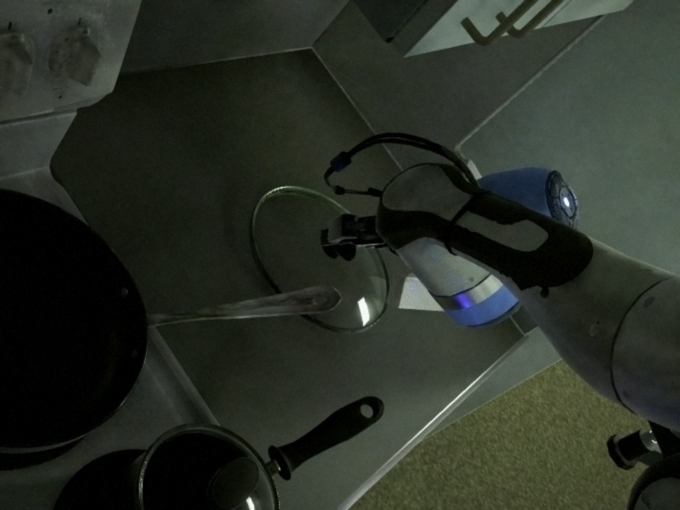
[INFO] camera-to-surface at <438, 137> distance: 135.9 centimeters
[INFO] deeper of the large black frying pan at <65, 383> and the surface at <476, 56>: The surface at <476, 56>
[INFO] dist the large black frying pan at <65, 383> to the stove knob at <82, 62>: 30.6 centimeters
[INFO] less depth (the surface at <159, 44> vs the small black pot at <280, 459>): The small black pot at <280, 459>
